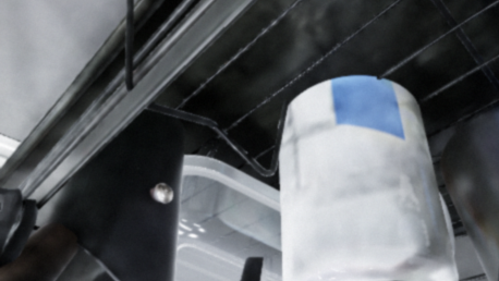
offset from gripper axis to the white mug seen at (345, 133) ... Move 1 centimetre left and 5 centimetres up.
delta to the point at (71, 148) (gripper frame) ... Go 13 centimetres left, 4 centimetres up and 2 centimetres forward.
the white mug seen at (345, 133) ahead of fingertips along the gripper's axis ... 2 centimetres.
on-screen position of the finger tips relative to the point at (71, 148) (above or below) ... Below.
